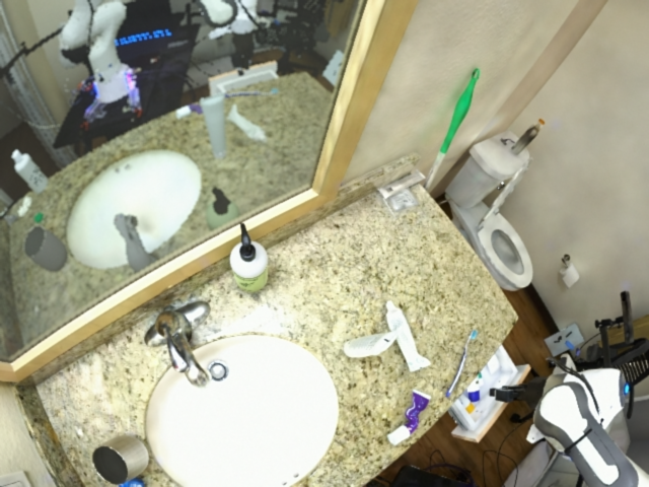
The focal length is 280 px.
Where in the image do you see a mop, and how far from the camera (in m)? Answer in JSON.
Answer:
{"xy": [463, 98], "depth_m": 0.527}

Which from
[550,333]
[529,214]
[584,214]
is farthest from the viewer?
[550,333]

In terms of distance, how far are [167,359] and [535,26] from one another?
1.181m

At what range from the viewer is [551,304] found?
156.8cm

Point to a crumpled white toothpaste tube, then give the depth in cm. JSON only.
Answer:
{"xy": [413, 362], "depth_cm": 53.5}

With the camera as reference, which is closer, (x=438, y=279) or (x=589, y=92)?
(x=438, y=279)

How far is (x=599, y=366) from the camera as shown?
2.888 feet

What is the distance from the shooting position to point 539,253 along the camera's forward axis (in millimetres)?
1524

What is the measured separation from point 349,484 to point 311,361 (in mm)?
295

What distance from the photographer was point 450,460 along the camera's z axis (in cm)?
116.3

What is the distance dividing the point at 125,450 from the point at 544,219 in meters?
2.128

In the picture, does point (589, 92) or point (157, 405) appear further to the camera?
point (589, 92)

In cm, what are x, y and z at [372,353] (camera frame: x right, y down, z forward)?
(7.1, 16.2, 38.7)

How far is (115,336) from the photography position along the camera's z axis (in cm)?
45.1

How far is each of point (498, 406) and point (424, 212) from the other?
60.6 cm

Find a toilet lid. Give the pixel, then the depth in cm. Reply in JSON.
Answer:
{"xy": [480, 224], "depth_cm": 126.8}

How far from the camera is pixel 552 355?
1.566 m

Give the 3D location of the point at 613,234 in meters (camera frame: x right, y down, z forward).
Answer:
(1.662, -0.050, 1.000)

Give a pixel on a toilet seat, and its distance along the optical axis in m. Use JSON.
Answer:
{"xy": [492, 256], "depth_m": 1.266}

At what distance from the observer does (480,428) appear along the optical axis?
0.563 meters

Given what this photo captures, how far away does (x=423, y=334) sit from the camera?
595mm

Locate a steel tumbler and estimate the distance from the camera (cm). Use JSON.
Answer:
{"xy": [119, 462], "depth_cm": 32.5}
